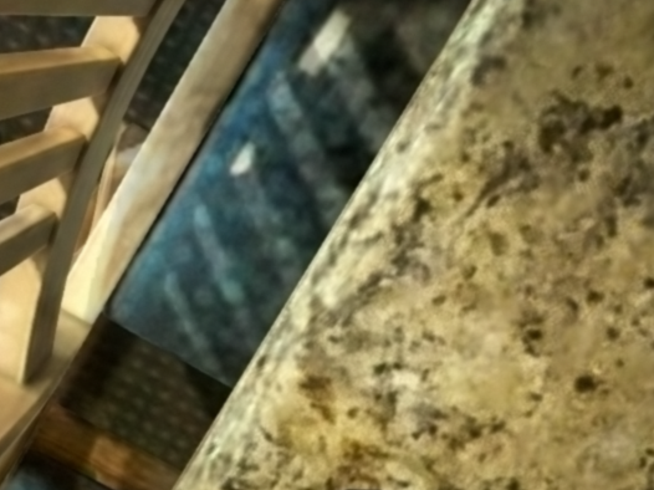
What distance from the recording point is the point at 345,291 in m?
0.285

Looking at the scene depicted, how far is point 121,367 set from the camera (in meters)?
1.331

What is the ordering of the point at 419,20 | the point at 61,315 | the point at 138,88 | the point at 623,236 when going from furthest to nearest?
the point at 138,88, the point at 61,315, the point at 419,20, the point at 623,236

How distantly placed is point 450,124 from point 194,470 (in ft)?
0.449

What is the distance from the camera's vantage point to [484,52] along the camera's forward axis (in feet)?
0.879

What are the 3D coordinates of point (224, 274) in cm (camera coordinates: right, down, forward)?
(-6.8, 1.9, 64.2)

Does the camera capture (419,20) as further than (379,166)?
Yes

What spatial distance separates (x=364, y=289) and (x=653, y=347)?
89 mm

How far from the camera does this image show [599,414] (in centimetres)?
29.7

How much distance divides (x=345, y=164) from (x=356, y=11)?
0.095 m

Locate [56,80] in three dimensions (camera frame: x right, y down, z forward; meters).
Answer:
(-0.114, -0.069, 0.410)

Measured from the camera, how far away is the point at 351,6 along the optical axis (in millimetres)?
599

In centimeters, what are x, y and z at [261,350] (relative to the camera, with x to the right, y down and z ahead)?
(-2.1, 3.3, 30.6)

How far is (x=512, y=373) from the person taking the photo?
0.292 meters

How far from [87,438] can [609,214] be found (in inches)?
23.11

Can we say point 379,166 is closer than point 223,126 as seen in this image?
Yes

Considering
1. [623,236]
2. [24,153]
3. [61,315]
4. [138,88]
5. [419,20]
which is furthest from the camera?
[138,88]

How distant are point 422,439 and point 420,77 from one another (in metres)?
0.351

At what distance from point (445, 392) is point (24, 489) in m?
0.487

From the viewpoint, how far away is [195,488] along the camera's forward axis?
12.08 inches

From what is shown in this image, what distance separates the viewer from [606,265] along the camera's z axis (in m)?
0.283

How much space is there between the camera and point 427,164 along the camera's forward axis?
0.275 metres

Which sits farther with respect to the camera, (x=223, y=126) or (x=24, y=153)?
(x=223, y=126)
